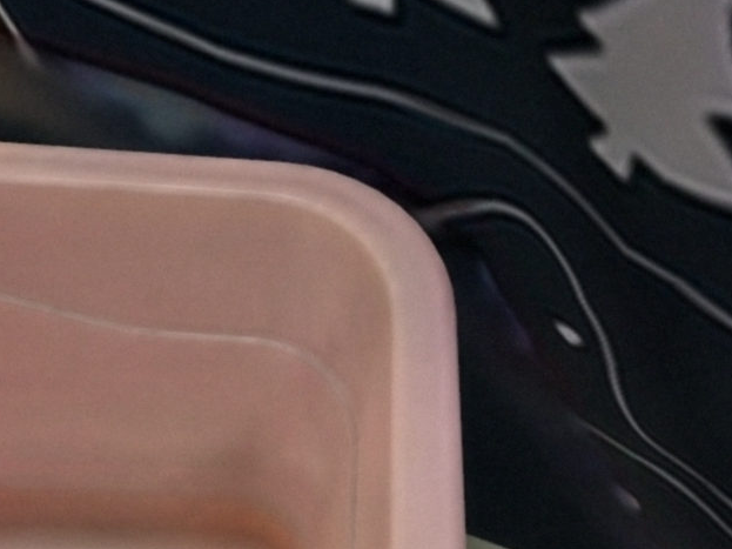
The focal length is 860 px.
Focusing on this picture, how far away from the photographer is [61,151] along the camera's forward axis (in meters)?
0.190

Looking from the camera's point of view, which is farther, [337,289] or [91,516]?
[91,516]

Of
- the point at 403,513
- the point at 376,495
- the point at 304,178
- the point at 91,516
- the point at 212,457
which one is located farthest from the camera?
the point at 91,516

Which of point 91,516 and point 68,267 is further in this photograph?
point 91,516

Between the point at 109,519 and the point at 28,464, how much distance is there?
4.1 cm

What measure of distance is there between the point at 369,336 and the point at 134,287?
0.197 feet

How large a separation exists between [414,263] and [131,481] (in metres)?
0.150

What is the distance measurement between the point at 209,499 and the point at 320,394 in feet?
0.288

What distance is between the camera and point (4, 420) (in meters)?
0.253

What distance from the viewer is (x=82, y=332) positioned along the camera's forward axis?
0.220 m

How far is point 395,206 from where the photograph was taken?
18.7 cm

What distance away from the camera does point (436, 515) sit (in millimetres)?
143

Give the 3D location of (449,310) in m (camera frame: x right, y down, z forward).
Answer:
(0.017, 0.007, 0.170)

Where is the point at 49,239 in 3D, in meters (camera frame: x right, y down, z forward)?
(-0.070, -0.008, 0.197)

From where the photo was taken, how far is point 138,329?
22.1cm

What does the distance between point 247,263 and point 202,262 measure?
1.0cm

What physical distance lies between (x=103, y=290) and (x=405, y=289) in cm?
8.0

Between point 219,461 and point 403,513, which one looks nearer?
point 403,513

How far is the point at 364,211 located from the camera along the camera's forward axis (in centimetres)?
18.5

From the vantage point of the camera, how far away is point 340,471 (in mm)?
223

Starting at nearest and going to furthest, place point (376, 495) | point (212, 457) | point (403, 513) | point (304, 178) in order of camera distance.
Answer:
point (403, 513) < point (376, 495) < point (304, 178) < point (212, 457)

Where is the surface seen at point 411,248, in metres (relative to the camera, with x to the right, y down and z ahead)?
(0.010, -0.005, 0.179)

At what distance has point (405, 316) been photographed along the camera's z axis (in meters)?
0.168
